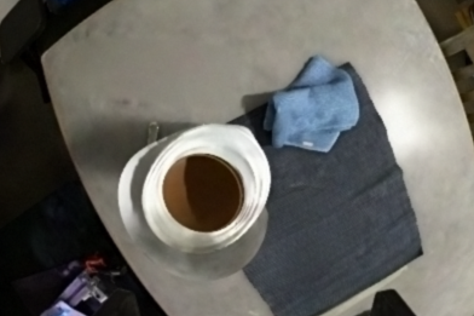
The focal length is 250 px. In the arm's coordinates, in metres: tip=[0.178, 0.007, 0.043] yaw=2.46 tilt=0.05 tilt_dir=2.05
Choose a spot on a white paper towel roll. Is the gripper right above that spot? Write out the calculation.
White paper towel roll: pixel (188, 185)
Spot straight below the gripper: (252, 248)
Offset right in the image ≈ -0.042 m
Offset up in the image ≈ 0.029 m
Image right, in the arm's axes = (cos(yaw), sin(yaw)) = (cos(2.46), sin(2.46)) = (-0.777, 0.630)
Image up, in the arm's axes = (-sin(yaw), cos(yaw)) = (-0.630, -0.777)
Move = offset right × image right + offset up × image up = -0.042 × (-0.777, 0.630) + 0.029 × (-0.630, -0.777) = (0.014, -0.049) m
Goal = tip + move = (0.178, 0.007) + (0.014, -0.049) = (0.192, -0.042) m
Distance to move = √(0.014² + (-0.049)²) = 0.051 m
Lined up (within 0.02 m)? 0.051 ≥ 0.02, so no
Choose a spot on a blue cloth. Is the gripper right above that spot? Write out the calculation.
Blue cloth: pixel (325, 85)
Spot straight below the gripper: (252, 248)
Offset right in the image ≈ 0.112 m
Offset up in the image ≈ 0.128 m
Image right, in the arm's axes = (cos(yaw), sin(yaw)) = (cos(2.46), sin(2.46)) = (-0.777, 0.630)
Image up, in the arm's axes = (-sin(yaw), cos(yaw)) = (-0.630, -0.777)
Move = offset right × image right + offset up × image up = 0.112 × (-0.777, 0.630) + 0.128 × (-0.630, -0.777) = (-0.168, -0.029) m
Goal = tip + move = (0.178, 0.007) + (-0.168, -0.029) = (0.010, -0.022) m
Distance to move = √((-0.168)² + (-0.029)²) = 0.170 m
Lined up (within 0.02 m)? 0.170 ≥ 0.02, so no
